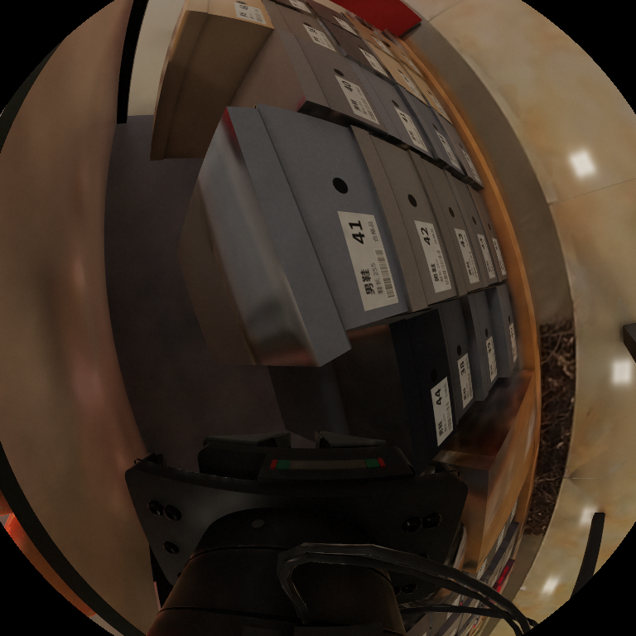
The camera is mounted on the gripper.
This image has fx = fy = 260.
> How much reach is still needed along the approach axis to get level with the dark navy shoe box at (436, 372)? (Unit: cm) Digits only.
14.7
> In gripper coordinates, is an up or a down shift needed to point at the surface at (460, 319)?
up
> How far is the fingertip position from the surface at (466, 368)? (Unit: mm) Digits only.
345
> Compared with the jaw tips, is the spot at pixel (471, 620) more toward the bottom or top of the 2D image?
bottom
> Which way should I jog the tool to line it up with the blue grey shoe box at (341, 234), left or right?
right
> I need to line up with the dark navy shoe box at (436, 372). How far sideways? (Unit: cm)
right: 15.8
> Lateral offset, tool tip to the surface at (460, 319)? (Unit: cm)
right: 24.7
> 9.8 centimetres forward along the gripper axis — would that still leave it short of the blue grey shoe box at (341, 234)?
no
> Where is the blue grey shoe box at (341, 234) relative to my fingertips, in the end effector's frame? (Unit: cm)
right: 2.7, up: 14.6 and forward: 4.0
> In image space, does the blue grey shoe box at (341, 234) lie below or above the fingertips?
above
